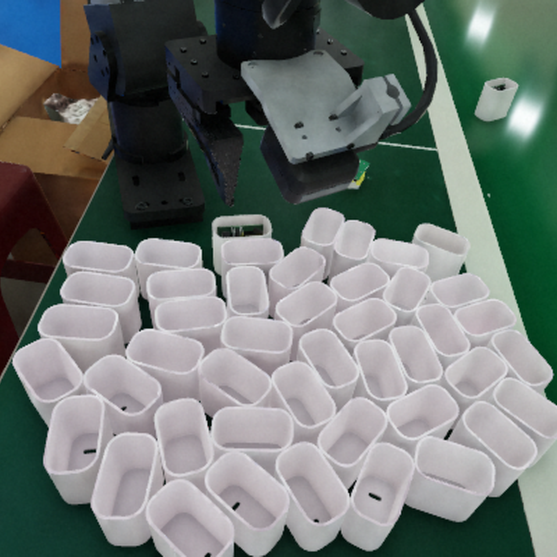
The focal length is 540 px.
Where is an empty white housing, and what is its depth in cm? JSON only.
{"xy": [171, 520], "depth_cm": 31.4}
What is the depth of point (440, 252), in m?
0.449
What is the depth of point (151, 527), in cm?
27.3
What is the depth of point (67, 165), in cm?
122.1
